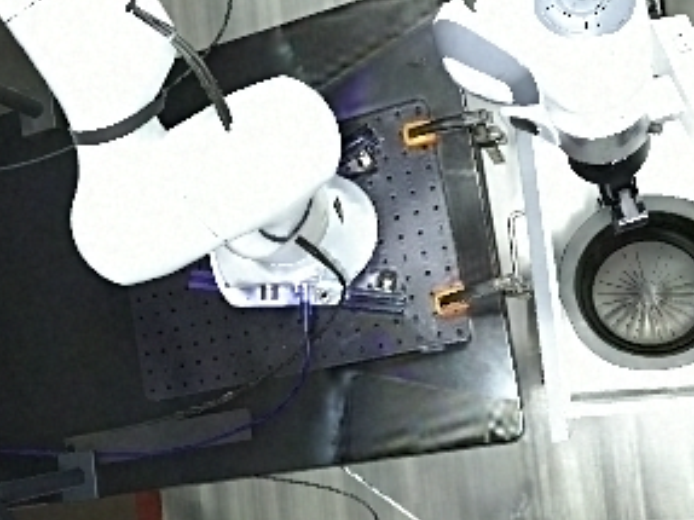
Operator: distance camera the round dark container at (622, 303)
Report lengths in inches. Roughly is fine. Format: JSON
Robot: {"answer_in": 38}
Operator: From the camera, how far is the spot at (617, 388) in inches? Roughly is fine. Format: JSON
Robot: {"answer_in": 43}
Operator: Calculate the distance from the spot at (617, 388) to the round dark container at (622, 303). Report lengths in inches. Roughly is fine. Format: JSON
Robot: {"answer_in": 7}
